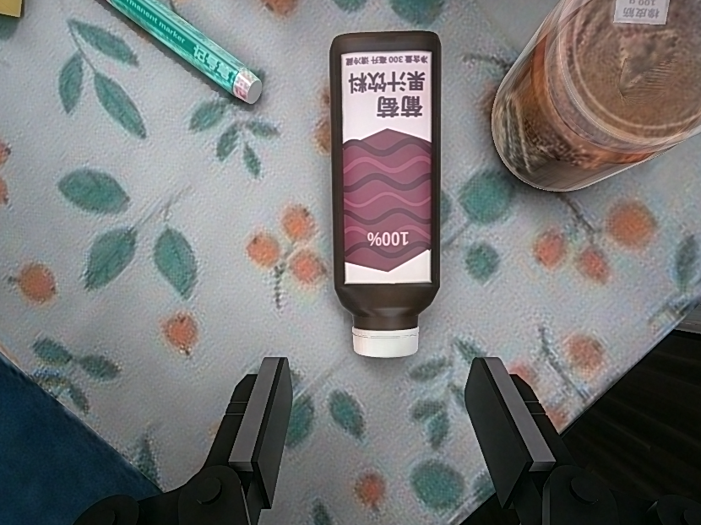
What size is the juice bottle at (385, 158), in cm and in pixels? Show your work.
True span ≈ 14.2 cm
Opposite edges: (385, 31), (385, 330)
Span in the image = 330 − 31 = 299 px
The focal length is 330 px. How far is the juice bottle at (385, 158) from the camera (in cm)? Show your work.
Depth = focal length × true span ÷ span in the image = 330 × 14.2 ÷ 299 = 15.7 cm
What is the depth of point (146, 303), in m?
0.215
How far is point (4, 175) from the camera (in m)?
0.210
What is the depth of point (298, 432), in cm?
22.0
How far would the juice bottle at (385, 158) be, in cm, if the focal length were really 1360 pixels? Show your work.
Depth = focal length × true span ÷ span in the image = 1360 × 14.2 ÷ 299 = 64.6 cm
